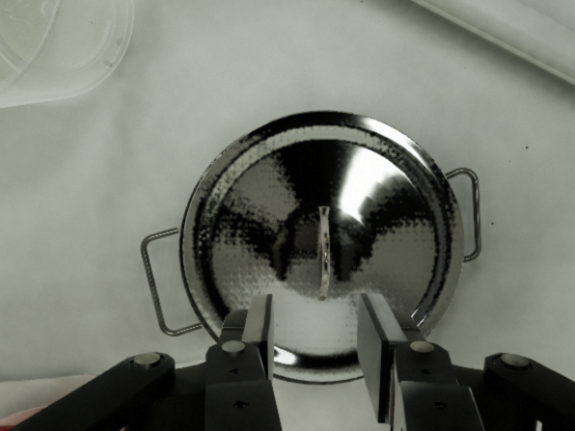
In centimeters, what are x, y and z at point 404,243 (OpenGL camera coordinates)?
(4.2, -1.0, -19.0)

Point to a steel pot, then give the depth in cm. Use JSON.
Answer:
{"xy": [189, 328], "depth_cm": 20.3}

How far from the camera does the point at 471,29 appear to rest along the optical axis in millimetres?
202

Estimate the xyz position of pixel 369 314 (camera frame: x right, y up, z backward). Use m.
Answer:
(0.022, -0.027, -0.144)

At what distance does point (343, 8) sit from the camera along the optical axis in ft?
0.692

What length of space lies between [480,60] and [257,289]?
12.8 cm

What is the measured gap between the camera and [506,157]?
22.3 centimetres

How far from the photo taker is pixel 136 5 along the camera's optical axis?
21.1 centimetres

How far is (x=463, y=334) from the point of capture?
0.239 metres

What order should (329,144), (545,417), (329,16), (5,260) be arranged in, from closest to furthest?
(545,417)
(329,144)
(329,16)
(5,260)

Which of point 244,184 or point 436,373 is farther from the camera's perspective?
point 244,184

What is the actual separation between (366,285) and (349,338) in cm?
2.2

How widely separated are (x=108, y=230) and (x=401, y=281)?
0.411ft

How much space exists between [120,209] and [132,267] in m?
0.026

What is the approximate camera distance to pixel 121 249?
231mm

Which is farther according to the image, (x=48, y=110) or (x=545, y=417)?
(x=48, y=110)

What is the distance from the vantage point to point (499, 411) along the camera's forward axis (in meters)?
0.110

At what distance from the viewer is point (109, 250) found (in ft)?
0.758
